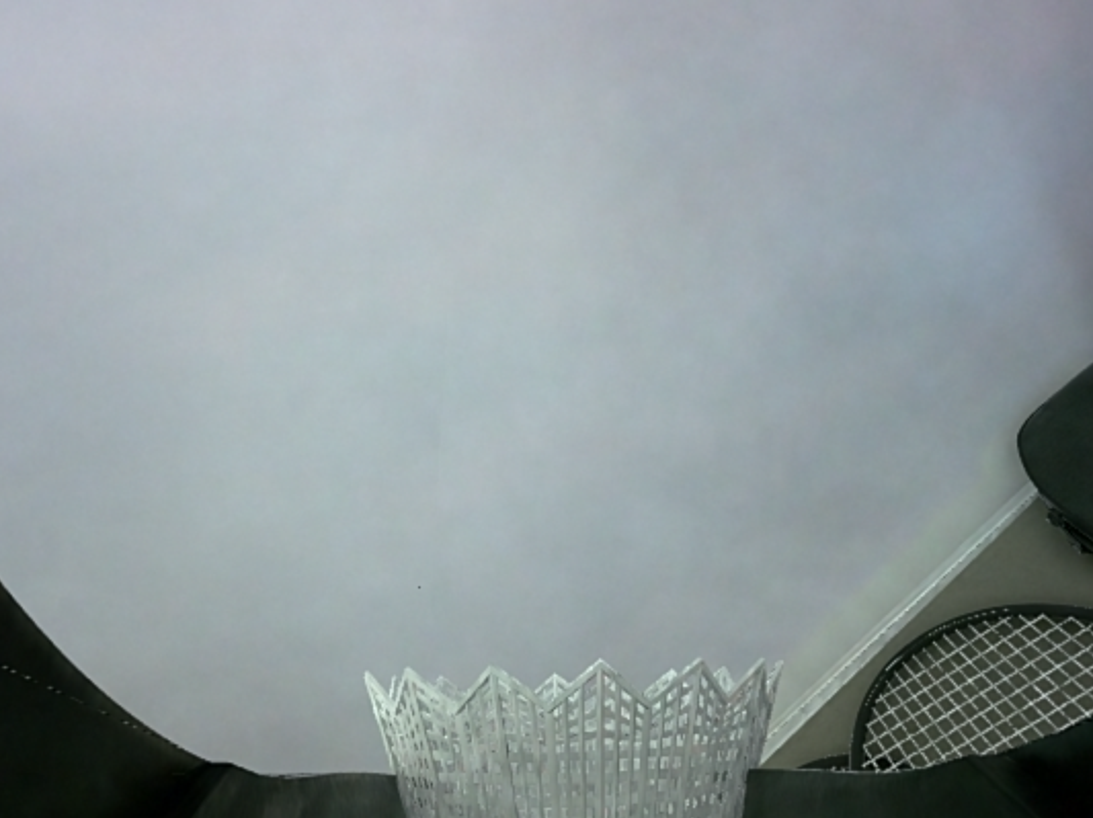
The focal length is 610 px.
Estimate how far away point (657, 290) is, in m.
0.392
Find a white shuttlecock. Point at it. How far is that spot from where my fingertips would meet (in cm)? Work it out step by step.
Where the fingertips would meet: at (574, 767), depth ≈ 10.0 cm
White shuttlecock: at (753, 722), depth ≈ 8.2 cm
Ahead = object depth − fingertip depth = 8.2 − 10.0 = -1.8 cm
Right of the fingertips ≈ 2.4 cm
Down from the fingertips ≈ -1.6 cm
Straight-line distance = √(ahead² + right² + down²) = √((-1.8)² + 2.4² + (-1.6)²) = 3.4 cm
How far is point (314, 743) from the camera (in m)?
0.427
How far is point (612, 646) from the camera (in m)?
0.441
